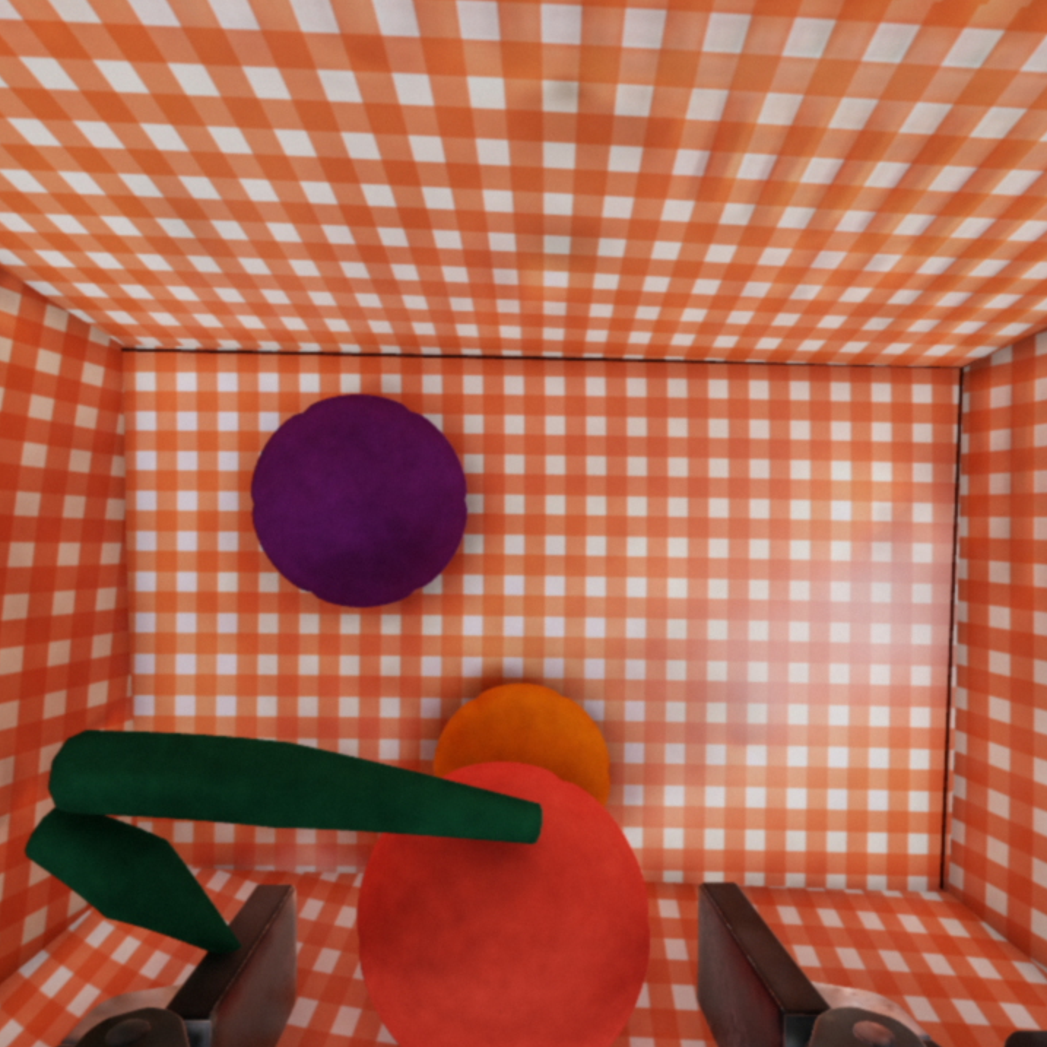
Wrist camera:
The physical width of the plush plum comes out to 4.5 centimeters.
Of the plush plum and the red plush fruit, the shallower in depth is the red plush fruit.
